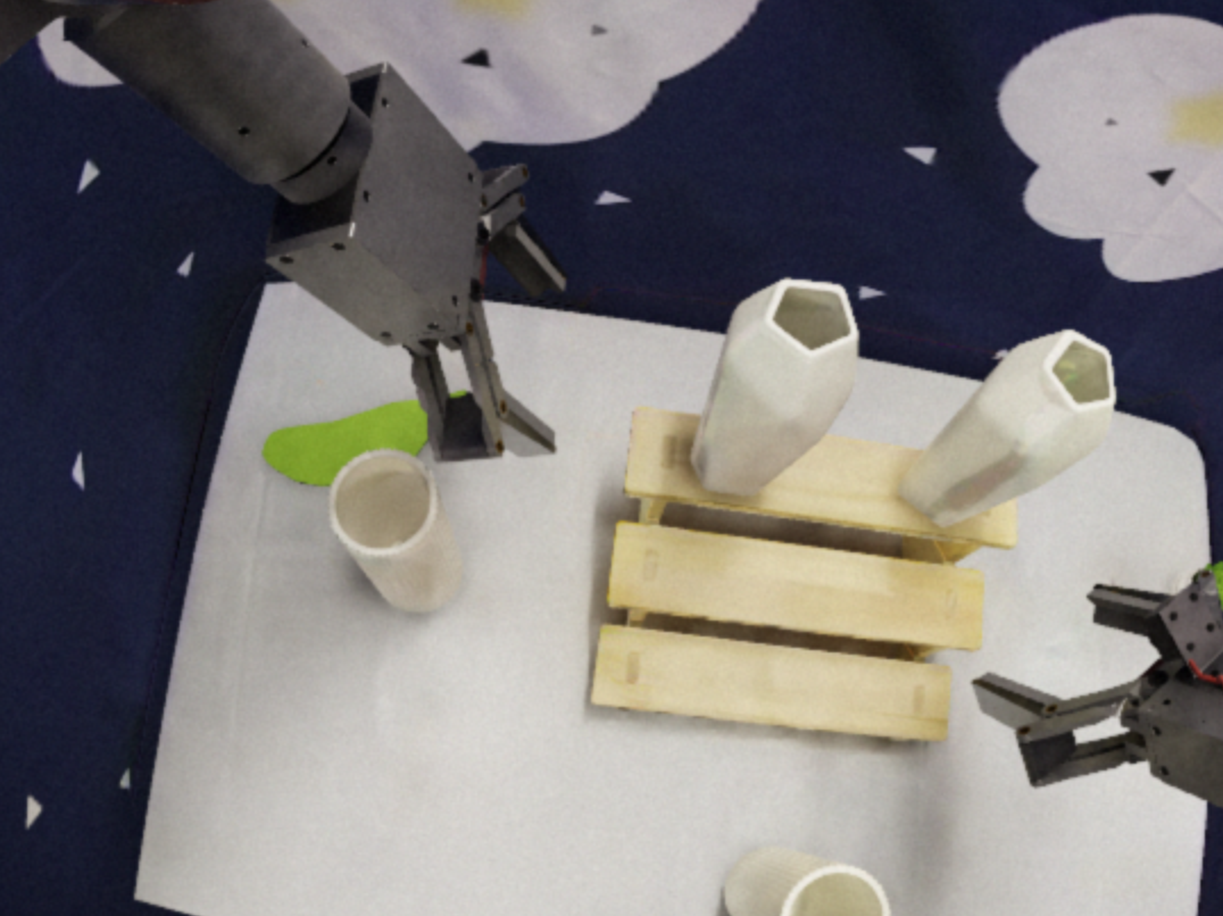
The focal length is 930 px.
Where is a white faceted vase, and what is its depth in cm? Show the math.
Location: (799, 321)
Endpoints: (716, 370), (843, 408)
Apparent span = √((843 − 716)² + (408 − 370)²) = 133 px
Actual span ≈ 7.4 cm
Distance = focal length × actual span ÷ apparent span = 930 × 7.4 ÷ 133 = 51.7 cm
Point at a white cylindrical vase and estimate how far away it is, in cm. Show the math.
Location: (401, 496)
Endpoints: (352, 555), (445, 508)
Apparent span = √((445 − 352)² + (555 − 508)²) = 104 px
Actual span ≈ 7.2 cm
Distance = focal length × actual span ÷ apparent span = 930 × 7.2 ÷ 104 = 64.4 cm
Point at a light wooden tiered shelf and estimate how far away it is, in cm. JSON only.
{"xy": [696, 676], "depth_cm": 73.4}
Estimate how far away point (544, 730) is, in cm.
77.5
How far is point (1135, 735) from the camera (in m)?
0.366
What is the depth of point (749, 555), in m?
0.702
